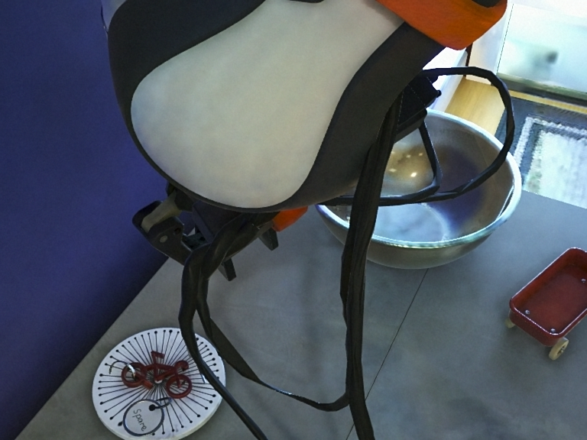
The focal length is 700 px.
[INFO] the round white tag at [148, 413]–the red cart at [557, 311] distance: 13.4 inches.
[INFO] the surface at [581, 111] z distance from camera: 83.3 inches.
[INFO] the round white tag at [148, 413] camera range: 21.0 inches.
[INFO] spatial distance the surface at [281, 422] to the surface at [479, 192]: 11.7 inches.
[INFO] camera distance difference the surface at [479, 192] vs the surface at [311, 379]: 4.5 inches.
[INFO] nearer of the surface at [362, 110] and the red cart at [557, 311]: The surface at [362, 110].
[INFO] true distance the surface at [362, 110] to the surface at [494, 356]: 16.9 inches.
[INFO] depth of the surface at [251, 359]: 22.8 inches.
